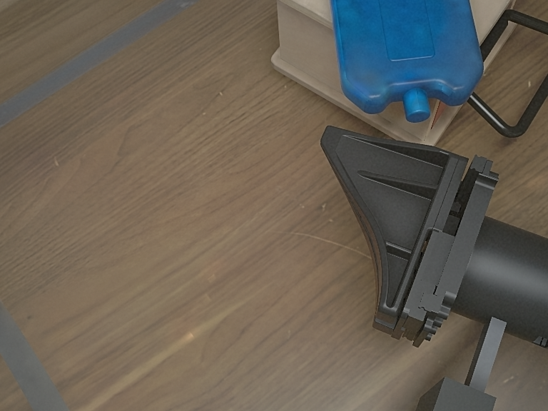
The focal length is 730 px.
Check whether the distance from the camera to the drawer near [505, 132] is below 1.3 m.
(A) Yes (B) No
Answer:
(A) Yes
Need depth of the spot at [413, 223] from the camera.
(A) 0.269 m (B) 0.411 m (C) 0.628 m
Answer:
(B) 0.411 m
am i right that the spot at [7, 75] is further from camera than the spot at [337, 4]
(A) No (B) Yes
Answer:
(B) Yes
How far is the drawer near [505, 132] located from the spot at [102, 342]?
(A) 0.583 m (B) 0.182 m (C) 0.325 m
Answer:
(C) 0.325 m
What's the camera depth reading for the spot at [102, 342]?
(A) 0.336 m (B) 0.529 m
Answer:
(B) 0.529 m
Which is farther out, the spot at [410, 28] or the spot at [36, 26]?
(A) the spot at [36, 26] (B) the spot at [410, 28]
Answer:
(A) the spot at [36, 26]
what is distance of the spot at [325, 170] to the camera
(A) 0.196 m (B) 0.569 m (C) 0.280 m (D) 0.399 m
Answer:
(B) 0.569 m
